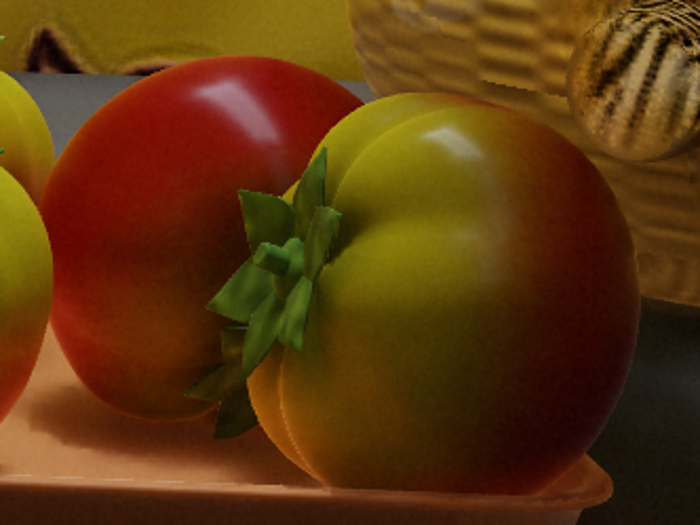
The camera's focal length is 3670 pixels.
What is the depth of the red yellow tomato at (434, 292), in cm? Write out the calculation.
Physical size: about 7.1 cm
Opposite edges: (226, 284), (640, 301)
Size in the image = sqrt((640 - 226)^2 + (301 - 284)^2) = 414 px
Distance = focal length * physical size / size in the image = 3670 * 7.1 / 414 = 62.9 cm
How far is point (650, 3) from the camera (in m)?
0.794
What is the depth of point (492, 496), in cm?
60.1
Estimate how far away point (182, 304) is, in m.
0.647
